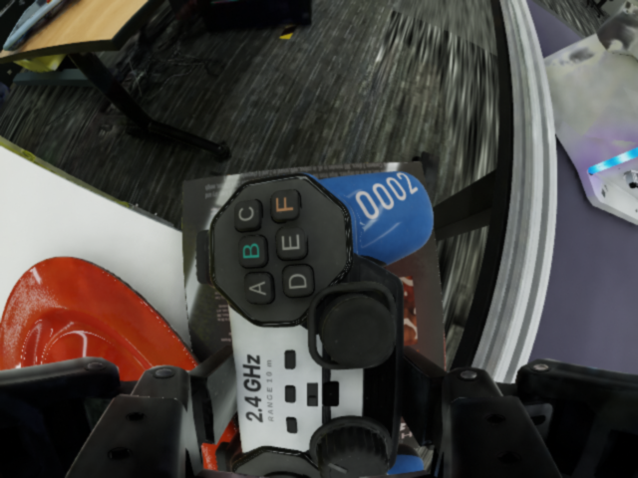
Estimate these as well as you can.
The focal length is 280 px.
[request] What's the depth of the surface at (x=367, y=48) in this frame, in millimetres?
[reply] 1060
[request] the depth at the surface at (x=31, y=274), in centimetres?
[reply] 12
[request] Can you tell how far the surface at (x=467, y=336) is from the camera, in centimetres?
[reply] 16
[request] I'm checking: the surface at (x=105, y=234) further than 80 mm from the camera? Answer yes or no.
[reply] yes
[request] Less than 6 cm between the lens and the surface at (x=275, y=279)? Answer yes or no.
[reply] no
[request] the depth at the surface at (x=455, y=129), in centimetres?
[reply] 100
